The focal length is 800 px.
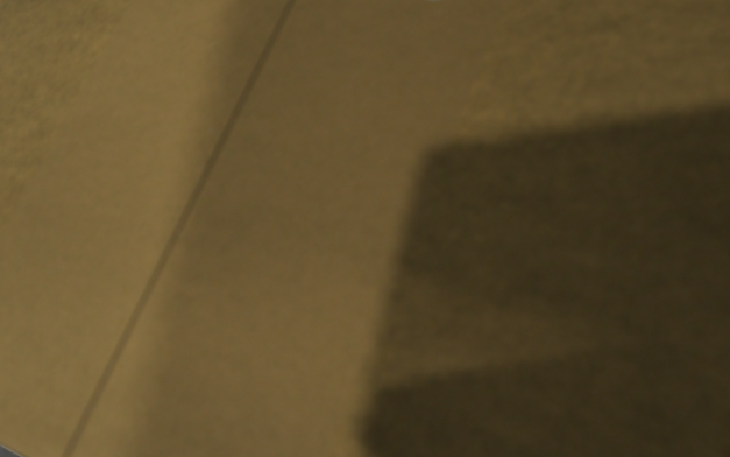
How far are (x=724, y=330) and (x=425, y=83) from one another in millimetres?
33

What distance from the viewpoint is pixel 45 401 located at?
2.90 inches

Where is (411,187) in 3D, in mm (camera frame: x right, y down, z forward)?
(4, -3, 67)

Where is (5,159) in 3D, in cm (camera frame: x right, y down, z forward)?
(-4.2, -0.8, 9.3)

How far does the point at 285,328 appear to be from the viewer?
0.216 ft

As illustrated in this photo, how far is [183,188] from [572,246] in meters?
0.039

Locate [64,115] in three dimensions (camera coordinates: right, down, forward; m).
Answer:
(-0.034, -0.013, 0.092)

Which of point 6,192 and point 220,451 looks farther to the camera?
point 6,192

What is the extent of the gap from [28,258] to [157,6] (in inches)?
1.28

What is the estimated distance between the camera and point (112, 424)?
2.72 inches

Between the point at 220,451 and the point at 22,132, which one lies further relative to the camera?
the point at 22,132

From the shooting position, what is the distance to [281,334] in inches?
2.59

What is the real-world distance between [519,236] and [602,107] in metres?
0.012

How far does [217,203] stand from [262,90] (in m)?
0.013

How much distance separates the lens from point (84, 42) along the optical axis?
0.097 meters

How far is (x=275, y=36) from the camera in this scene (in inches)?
3.25

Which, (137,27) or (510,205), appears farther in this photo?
(137,27)

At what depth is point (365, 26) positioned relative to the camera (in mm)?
77

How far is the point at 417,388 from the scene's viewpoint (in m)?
0.058

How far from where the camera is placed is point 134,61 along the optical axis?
0.298 ft

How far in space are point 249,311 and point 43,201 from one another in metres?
0.033
